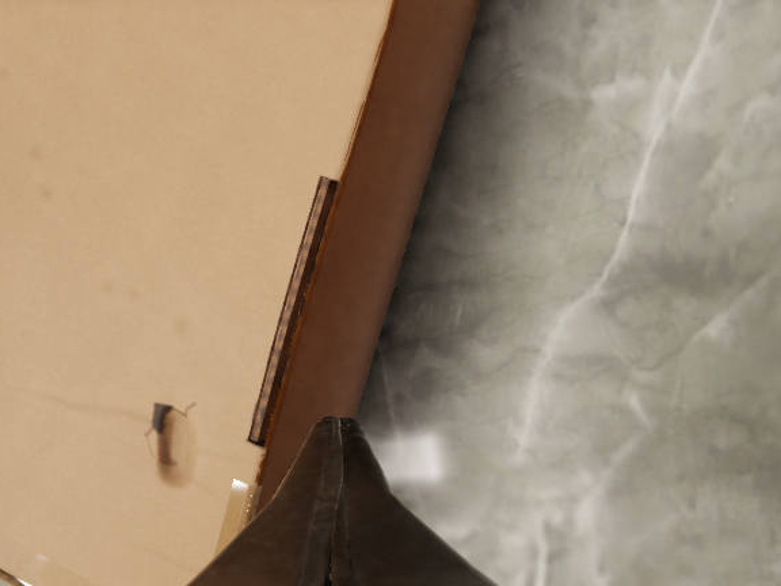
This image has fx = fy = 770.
Distance from the fingertips to the surface at (312, 276): 1.5 in.
Measured sideways from the fingers, the position of the surface at (707, 29) is 3.9 in to the right.
Measured along the approach axis, the fingertips are short of the surface at (707, 29) by 3.8 in.
